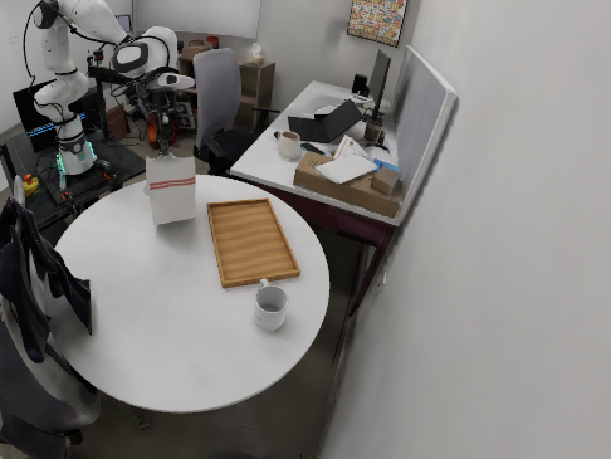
Estimate how far from the lens the wooden tray @ (x=239, y=232) is. 94.8 cm
For the log: distance between the large brown cardboard box @ (x=372, y=200) and the dark jacket @ (x=8, y=257)? 114.4 cm
Depth of the white cloth @ (x=169, y=179) from the viewer? 73.1 cm
dist the laptop @ (x=341, y=115) to the desk chair @ (x=224, y=89)? 83.1 cm
Distance to the spot at (x=319, y=420) exceeds distance to the dark jacket @ (x=8, y=257) by how much? 88.4 cm
Is the large brown cardboard box @ (x=372, y=200) further back in the scene than the desk chair @ (x=224, y=89)? No
Can you tell if the spot at (x=536, y=57) is closer to the camera than the laptop @ (x=341, y=115)? Yes
